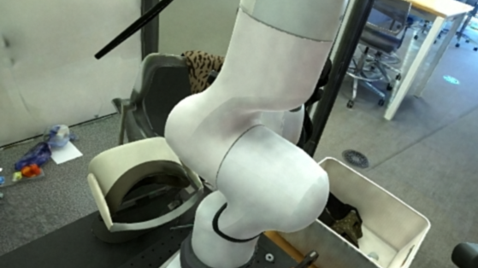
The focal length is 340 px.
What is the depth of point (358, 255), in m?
0.887
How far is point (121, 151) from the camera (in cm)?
64.4
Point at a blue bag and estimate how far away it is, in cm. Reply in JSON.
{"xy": [36, 152], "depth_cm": 188.8}
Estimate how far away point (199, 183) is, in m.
0.716
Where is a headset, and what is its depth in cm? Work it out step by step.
Location: (123, 173)
Edge pixels: (129, 143), (161, 224)
Size in the image = √((161 - 129)² + (224 - 143)²) = 87 px
Physical size ≈ 16.9 cm
Depth = focal length × physical size / size in the image = 340 × 16.9 / 87 = 66.0 cm
